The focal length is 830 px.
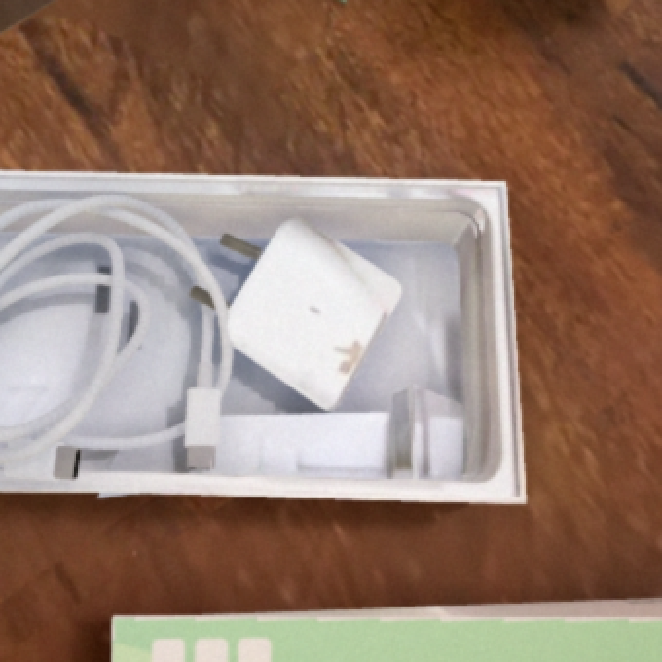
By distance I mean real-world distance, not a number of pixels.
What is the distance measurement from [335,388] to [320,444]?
0.020 metres

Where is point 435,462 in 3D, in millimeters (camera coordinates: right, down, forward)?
(31, 39, 254)

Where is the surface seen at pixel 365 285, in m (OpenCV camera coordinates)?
(0.010, -0.014, 0.252)

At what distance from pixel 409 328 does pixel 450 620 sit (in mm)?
92

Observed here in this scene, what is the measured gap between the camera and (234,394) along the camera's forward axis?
0.880 ft

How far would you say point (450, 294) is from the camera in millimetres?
276

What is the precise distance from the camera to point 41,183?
0.776 ft

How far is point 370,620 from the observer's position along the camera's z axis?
22.0 centimetres

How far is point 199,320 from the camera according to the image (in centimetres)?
27.1

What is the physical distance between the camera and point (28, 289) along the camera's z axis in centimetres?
25.1

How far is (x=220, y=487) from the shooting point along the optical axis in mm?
226

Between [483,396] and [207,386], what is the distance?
8.2cm

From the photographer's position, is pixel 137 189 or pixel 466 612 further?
pixel 466 612

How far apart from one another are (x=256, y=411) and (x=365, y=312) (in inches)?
1.96

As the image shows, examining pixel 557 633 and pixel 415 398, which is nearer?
pixel 557 633

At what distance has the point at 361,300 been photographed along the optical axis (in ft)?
0.823

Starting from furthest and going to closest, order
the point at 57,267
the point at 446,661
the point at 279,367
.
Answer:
the point at 57,267 → the point at 279,367 → the point at 446,661
